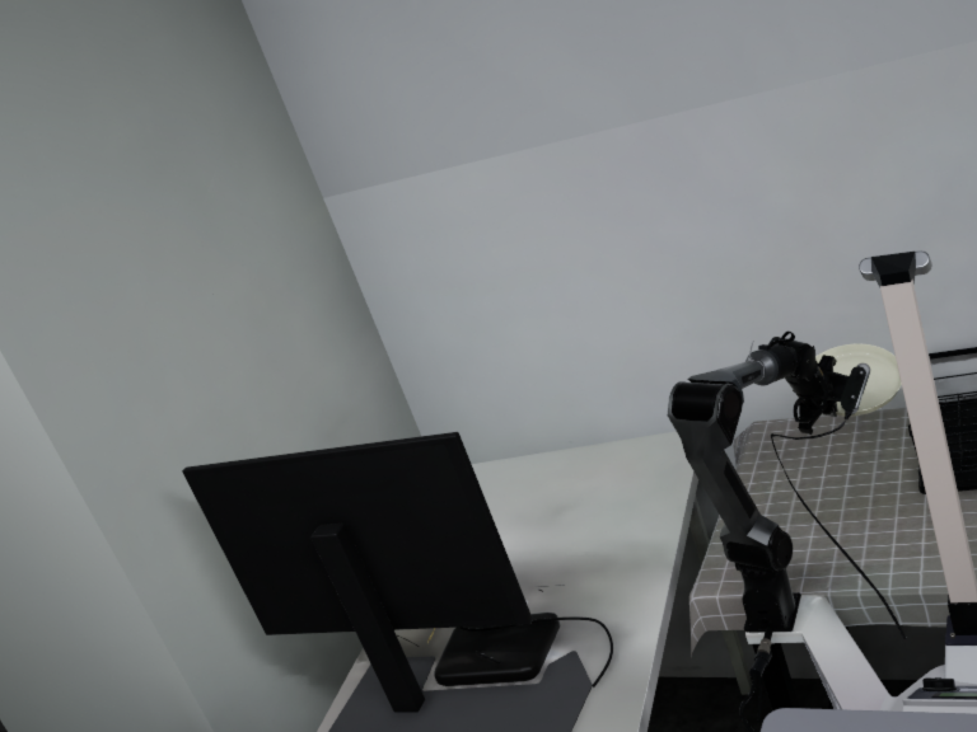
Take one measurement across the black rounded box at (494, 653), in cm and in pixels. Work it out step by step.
Real span ≈ 20.2 cm
Edge pixels: (440, 658), (549, 650)
Span in pixels = √((549 − 440)² + (658 − 650)²) = 109 px
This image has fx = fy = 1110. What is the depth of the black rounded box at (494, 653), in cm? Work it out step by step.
Depth = focal length × real span ÷ span in pixels = 1110 × 20.2 ÷ 109 = 205.7 cm
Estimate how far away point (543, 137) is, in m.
2.287
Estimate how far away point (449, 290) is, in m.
2.558
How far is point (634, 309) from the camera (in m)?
2.402
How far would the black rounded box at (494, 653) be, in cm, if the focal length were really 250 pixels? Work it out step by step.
Depth = focal length × real span ÷ span in pixels = 250 × 20.2 ÷ 109 = 46.3 cm
